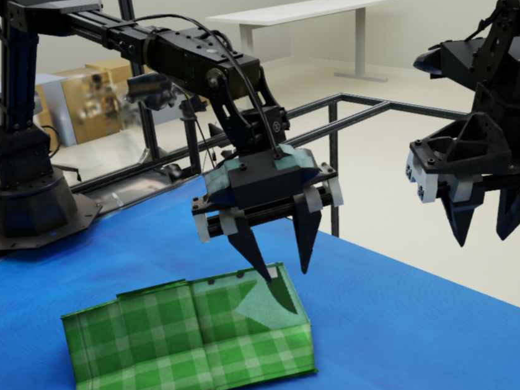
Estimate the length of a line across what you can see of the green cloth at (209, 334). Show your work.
True size ≈ 27.7 cm
Opposite edges: (73, 371), (304, 310)
Apparent size = √((304 − 73)² + (371 − 310)²) = 239 px
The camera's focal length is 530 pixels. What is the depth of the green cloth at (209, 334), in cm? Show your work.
Depth = focal length × true size / apparent size = 530 × 27.7 / 239 = 61.4 cm
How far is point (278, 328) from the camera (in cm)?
65.6
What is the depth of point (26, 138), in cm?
83.4
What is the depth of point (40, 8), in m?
0.59
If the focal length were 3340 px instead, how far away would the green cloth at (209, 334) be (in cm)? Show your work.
Depth = focal length × true size / apparent size = 3340 × 27.7 / 239 = 387.1 cm
